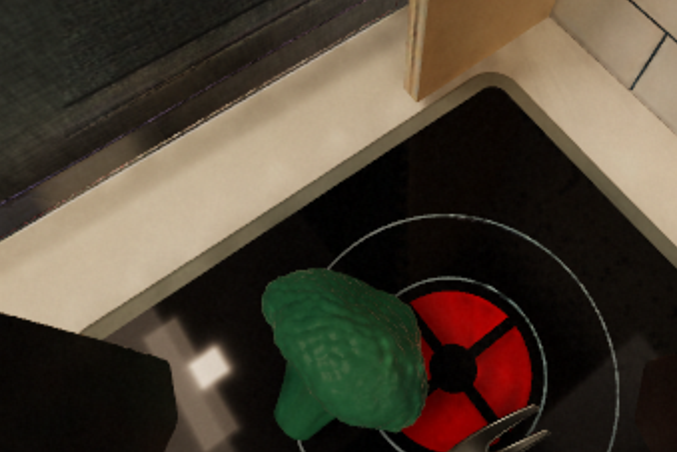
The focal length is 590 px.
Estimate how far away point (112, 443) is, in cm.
7.1
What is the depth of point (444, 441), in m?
0.183
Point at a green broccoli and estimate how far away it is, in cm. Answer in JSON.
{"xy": [350, 333], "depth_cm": 15.2}
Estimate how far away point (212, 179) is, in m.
0.222
